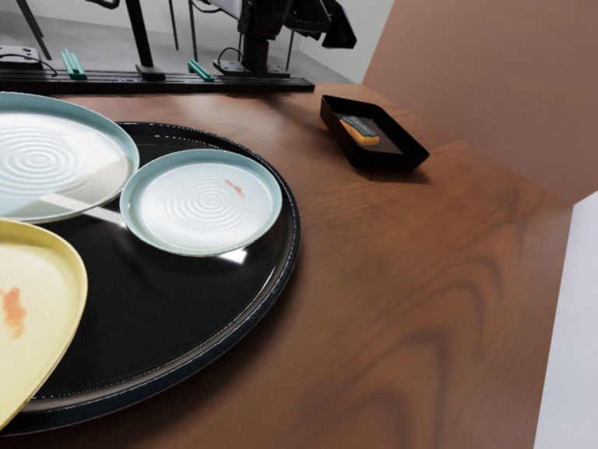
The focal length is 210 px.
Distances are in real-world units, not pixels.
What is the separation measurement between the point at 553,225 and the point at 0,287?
33.74 inches

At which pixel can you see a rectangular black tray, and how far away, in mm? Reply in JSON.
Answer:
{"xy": [402, 158], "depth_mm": 437}

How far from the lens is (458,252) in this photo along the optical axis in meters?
0.342

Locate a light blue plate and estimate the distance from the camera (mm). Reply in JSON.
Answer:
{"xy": [172, 204], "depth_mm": 263}

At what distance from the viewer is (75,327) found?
0.137 metres

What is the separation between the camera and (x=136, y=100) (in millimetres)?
411

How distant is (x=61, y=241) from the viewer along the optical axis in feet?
0.559

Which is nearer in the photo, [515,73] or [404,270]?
[404,270]

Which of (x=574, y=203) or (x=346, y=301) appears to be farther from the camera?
(x=574, y=203)

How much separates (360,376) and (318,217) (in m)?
0.197

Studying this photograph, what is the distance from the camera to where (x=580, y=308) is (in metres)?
0.281

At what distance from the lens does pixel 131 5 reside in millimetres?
374

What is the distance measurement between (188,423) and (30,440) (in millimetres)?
89

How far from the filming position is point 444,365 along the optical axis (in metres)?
0.220

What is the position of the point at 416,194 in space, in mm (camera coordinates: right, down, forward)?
(237, -61, 429)

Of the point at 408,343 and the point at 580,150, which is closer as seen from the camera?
the point at 408,343

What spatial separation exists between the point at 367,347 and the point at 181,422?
0.166 m

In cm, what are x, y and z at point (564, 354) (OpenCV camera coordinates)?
(30.4, 14.8, 24.3)

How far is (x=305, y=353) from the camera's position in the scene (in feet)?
0.647
